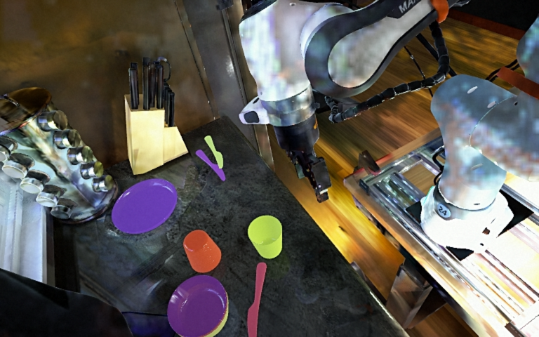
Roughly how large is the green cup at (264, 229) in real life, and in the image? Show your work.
Real size: about 9.6 cm
Edges: (264, 215), (264, 257)
Size in pixels = 257 - 215 = 42 px
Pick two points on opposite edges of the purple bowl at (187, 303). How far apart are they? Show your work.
Real size: about 11.1 cm
Edges: (177, 287), (216, 325)
Size in pixels = sqrt((216 - 177)^2 + (325 - 287)^2) = 54 px
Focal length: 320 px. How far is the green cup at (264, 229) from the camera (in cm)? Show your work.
Distance = focal length * real size / size in pixels = 320 * 9.6 / 42 = 73.1 cm
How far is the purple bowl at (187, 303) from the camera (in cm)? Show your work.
Distance = focal length * real size / size in pixels = 320 * 11.1 / 54 = 65.8 cm
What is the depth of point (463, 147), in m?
0.61
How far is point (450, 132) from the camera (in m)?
0.61
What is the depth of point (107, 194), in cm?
93.6
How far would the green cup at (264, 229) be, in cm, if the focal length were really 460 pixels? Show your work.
Distance = focal length * real size / size in pixels = 460 * 9.6 / 42 = 105.1 cm
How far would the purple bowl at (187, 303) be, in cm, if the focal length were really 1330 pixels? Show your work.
Distance = focal length * real size / size in pixels = 1330 * 11.1 / 54 = 273.4 cm
